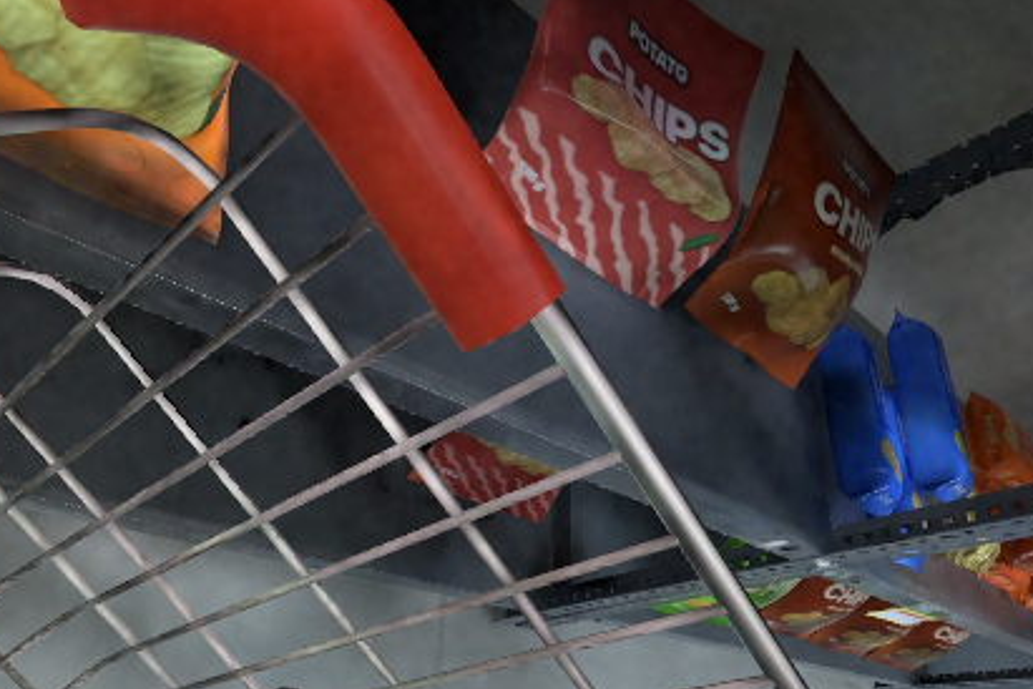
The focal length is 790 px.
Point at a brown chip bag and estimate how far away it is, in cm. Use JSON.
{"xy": [777, 295], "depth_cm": 66.4}
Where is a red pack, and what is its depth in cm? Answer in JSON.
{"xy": [624, 194], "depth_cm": 55.9}
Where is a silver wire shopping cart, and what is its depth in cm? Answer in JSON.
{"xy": [343, 16], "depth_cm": 13.3}
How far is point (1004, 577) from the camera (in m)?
1.057
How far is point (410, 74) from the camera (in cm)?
13.9
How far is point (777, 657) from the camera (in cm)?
17.7
